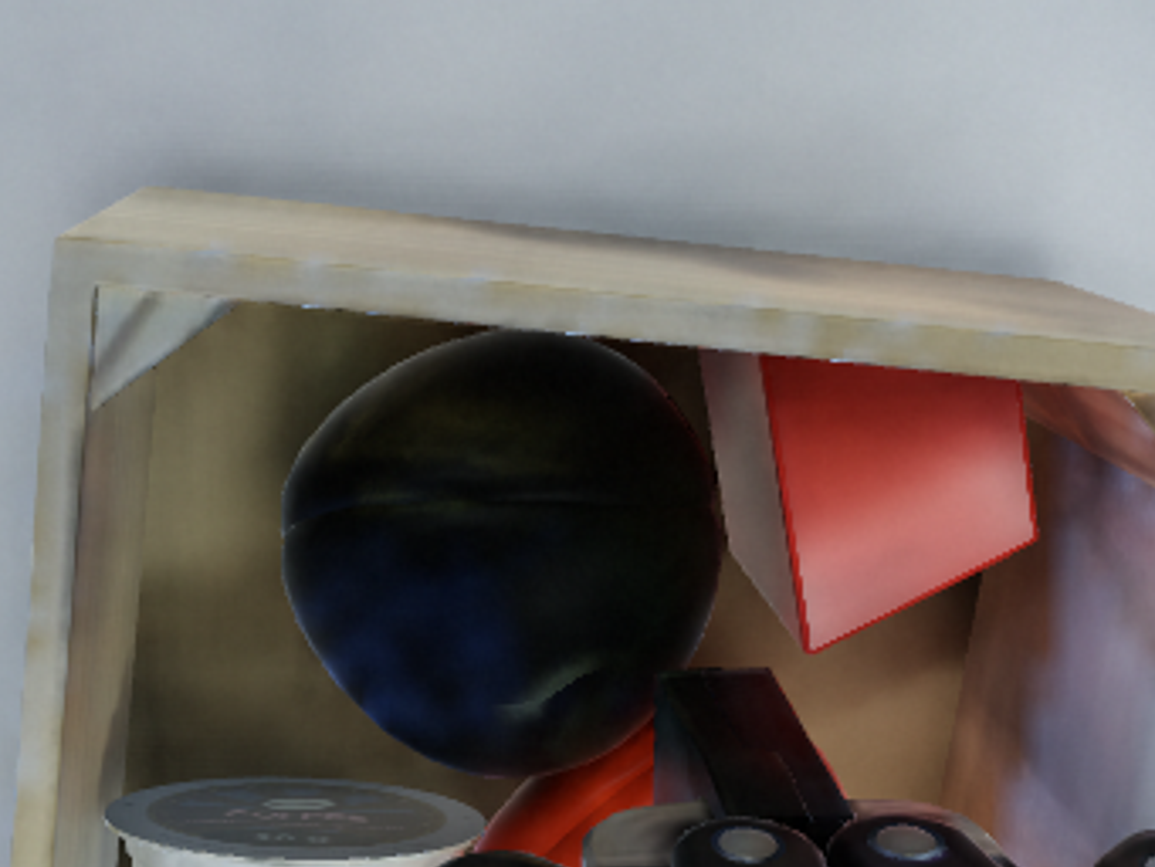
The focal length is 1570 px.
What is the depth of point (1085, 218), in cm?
22.2
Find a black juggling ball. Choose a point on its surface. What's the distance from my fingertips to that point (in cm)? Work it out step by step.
Where the fingertips would meet: pixel (710, 750), depth ≈ 16.8 cm
Black juggling ball: pixel (438, 590), depth ≈ 17.7 cm
Ahead = object depth - fingertip depth = 17.7 - 16.8 = 0.9 cm
Right of the fingertips ≈ -2.9 cm
Down from the fingertips ≈ -1.6 cm
Total distance = √(ahead² + right² + down²) = √(0.9² + (-2.9)² + (-1.6)²) = 3.4 cm
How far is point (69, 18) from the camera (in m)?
0.216
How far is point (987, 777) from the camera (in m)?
0.220
